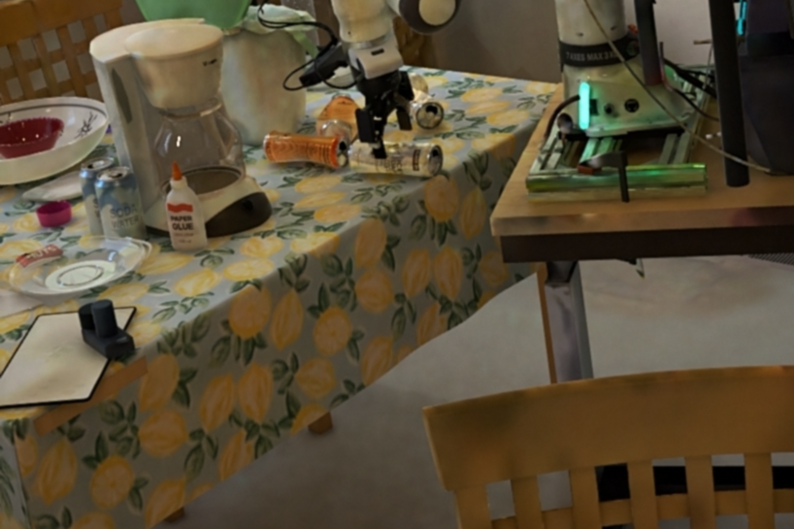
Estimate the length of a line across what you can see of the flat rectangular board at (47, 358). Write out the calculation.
Physical size: about 13.6 cm
Endpoints: (7, 362), (100, 355)
Size in pixels = sqrt((100 - 7)^2 + (362 - 355)^2) = 93 px
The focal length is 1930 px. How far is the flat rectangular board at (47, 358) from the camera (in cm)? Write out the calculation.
Distance = focal length * physical size / size in pixels = 1930 * 13.6 / 93 = 282.2 cm
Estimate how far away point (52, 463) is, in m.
2.606
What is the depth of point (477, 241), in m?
3.302
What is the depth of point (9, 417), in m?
2.571
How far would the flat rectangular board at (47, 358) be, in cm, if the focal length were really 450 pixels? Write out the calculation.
Distance = focal length * physical size / size in pixels = 450 * 13.6 / 93 = 65.8 cm
